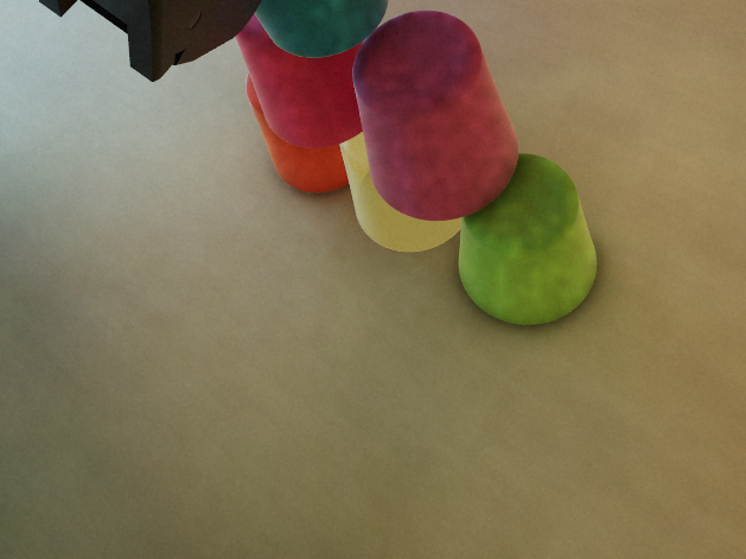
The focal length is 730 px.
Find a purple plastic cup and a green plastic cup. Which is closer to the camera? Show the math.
Purple plastic cup: pixel (440, 138), depth ≈ 31.2 cm
Green plastic cup: pixel (512, 246), depth ≈ 34.8 cm
Comparison: 31.2 < 34.8
Closer: purple plastic cup
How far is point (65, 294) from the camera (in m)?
0.524
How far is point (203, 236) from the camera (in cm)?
50.8
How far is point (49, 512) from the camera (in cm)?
45.8
